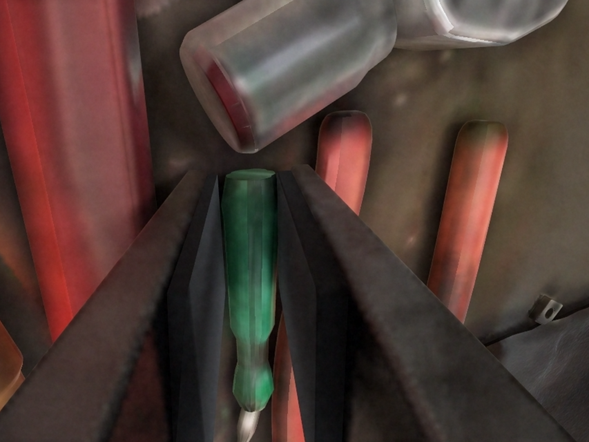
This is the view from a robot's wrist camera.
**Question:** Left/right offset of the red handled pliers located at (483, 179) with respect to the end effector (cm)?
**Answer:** right: 5.7 centimeters

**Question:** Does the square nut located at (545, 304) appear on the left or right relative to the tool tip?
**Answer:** right

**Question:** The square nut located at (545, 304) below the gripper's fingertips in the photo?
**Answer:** yes

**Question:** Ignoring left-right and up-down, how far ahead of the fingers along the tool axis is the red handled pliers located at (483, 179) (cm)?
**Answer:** 1.3 centimeters

